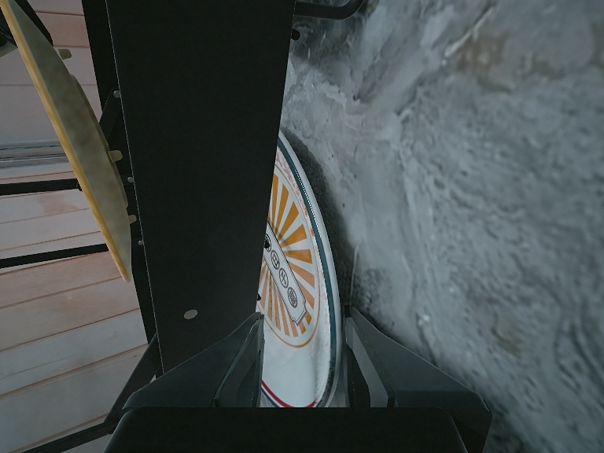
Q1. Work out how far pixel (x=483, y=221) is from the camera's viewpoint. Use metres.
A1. 0.096 m.

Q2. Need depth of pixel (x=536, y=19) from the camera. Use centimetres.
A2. 7.6 cm.

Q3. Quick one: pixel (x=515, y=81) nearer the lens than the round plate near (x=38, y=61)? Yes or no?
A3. Yes.

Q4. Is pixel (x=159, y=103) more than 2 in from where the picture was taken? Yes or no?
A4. Yes.

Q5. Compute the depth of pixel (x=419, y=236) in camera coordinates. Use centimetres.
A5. 11.7 cm.

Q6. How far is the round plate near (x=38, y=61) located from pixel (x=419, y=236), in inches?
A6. 6.6 in.

